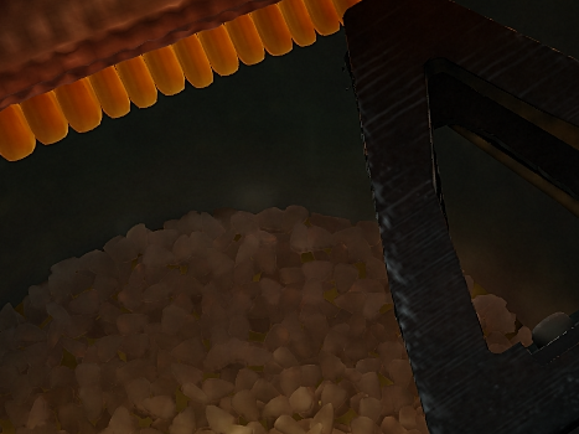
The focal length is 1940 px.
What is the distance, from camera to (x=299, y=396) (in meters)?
0.597

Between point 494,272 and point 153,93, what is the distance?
332 mm

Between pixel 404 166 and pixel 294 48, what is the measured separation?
27.2 cm

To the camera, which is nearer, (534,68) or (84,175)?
(534,68)

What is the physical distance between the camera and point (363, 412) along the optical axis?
596mm

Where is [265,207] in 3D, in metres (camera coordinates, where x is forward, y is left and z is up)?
(0.637, 0.008, 0.003)

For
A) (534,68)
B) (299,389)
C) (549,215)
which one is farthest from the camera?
(299,389)

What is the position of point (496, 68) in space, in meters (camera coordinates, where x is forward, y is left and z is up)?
(0.281, -0.030, 0.021)

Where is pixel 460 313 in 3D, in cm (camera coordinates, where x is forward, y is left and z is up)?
(25.9, -2.3, -1.3)

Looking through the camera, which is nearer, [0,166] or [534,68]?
[534,68]

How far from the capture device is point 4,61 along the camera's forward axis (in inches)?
10.87

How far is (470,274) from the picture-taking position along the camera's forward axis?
0.628 meters

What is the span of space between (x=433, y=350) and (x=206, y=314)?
366mm

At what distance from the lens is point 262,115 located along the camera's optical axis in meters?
0.582

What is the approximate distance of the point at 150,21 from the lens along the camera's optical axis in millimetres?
280

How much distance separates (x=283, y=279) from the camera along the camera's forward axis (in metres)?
0.622

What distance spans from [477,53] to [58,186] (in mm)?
323

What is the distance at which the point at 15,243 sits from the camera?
1.979ft

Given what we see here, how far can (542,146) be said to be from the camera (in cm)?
30.4

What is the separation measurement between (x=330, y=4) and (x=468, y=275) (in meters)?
0.336

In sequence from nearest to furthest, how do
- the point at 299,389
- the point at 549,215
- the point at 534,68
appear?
the point at 534,68, the point at 549,215, the point at 299,389

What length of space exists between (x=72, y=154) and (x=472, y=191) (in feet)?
0.395

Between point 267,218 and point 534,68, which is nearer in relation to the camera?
point 534,68
